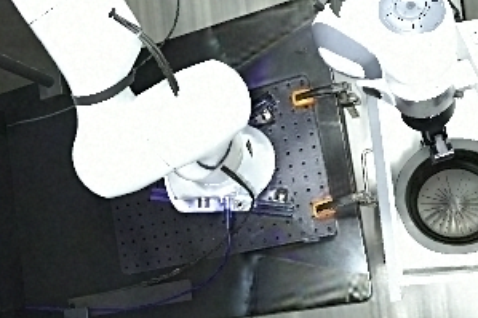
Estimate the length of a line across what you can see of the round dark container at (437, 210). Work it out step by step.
Actual size ~ 18.5 cm
Edge pixels: (461, 137), (461, 254)
Size in pixels = 254 - 137 = 117 px
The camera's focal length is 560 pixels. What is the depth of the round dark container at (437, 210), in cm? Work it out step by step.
Depth = focal length * actual size / size in pixels = 560 * 18.5 / 117 = 88.5 cm
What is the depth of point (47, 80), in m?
1.22
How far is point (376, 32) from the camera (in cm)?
62.6
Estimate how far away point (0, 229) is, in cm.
122.6
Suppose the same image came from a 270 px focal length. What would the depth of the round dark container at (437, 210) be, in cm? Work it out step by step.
Depth = focal length * actual size / size in pixels = 270 * 18.5 / 117 = 42.7 cm
